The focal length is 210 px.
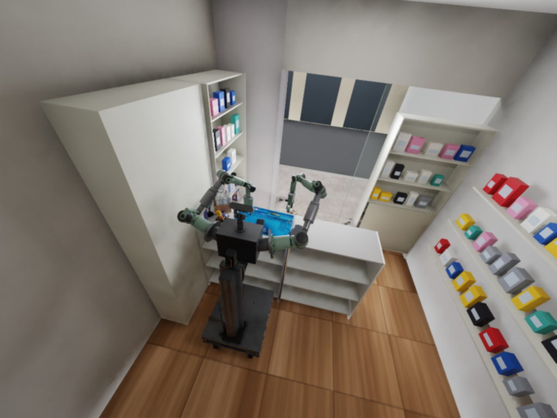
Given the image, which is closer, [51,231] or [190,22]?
[51,231]

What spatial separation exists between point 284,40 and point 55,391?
10.589ft

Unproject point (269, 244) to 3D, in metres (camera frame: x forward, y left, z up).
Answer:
(1.339, 0.057, -0.225)

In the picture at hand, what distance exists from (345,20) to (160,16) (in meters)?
1.561

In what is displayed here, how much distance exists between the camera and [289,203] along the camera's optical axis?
6.037 feet

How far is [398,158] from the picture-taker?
2.548 metres

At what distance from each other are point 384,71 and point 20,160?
2731 mm

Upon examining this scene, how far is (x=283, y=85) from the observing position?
7.564ft

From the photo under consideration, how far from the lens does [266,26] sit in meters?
2.056

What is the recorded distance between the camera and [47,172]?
1.010m

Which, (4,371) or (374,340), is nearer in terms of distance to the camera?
(4,371)

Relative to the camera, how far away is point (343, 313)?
7.807 feet

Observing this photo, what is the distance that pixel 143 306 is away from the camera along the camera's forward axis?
6.283ft

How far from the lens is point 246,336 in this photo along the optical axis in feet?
6.087

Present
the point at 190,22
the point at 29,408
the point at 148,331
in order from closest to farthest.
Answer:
1. the point at 29,408
2. the point at 190,22
3. the point at 148,331

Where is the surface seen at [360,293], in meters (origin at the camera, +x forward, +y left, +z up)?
(2.159, -0.852, -0.868)

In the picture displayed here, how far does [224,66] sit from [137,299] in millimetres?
2511

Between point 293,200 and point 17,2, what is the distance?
1720 mm

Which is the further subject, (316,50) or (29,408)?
(316,50)

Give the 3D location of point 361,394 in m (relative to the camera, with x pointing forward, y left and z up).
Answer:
(1.897, -0.753, -1.682)

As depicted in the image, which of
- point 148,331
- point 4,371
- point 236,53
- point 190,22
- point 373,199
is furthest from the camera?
point 373,199

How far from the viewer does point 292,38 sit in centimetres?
207.1

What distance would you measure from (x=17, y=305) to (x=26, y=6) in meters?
1.300
